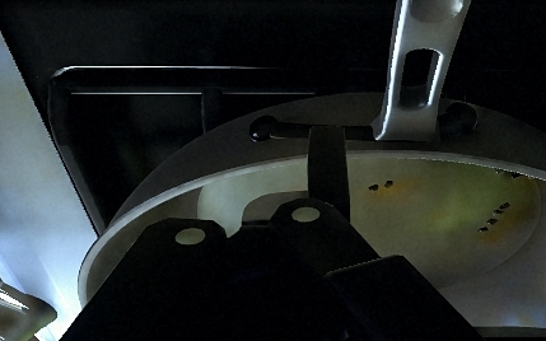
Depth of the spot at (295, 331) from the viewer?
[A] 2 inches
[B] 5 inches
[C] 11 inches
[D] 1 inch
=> B
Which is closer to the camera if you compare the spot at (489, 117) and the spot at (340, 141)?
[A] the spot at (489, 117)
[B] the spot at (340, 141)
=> B
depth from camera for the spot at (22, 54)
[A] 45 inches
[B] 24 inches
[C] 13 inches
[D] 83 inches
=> C
